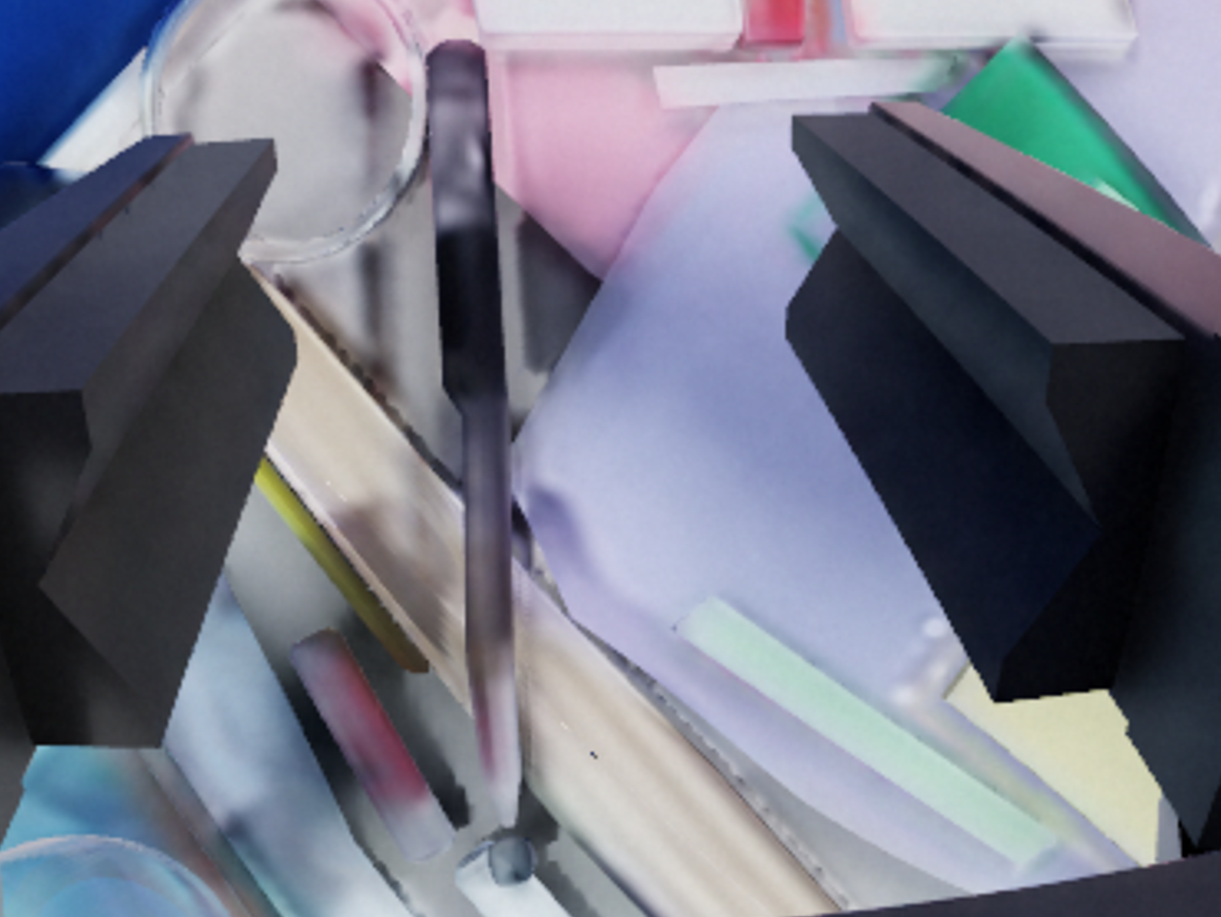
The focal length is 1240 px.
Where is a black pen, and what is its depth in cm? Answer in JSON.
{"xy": [480, 272], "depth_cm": 20.7}
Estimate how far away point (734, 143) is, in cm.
21.7
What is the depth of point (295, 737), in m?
0.212
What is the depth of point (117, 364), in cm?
6.1
